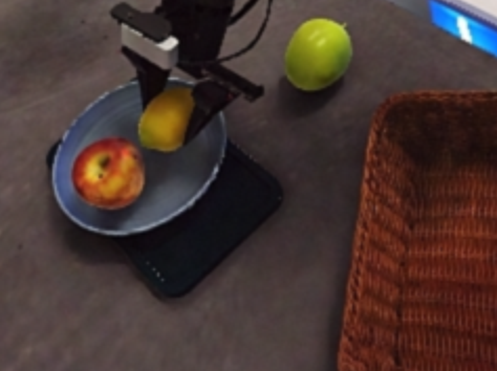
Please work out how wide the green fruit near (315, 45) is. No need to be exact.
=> I'd put it at 7 centimeters.
